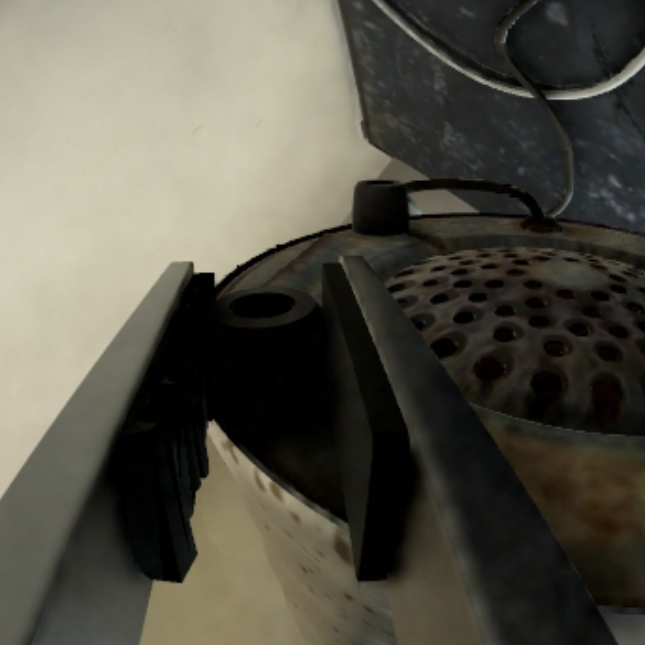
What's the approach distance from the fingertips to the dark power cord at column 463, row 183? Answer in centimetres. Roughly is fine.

11 cm

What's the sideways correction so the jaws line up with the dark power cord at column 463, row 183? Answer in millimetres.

72 mm to the right

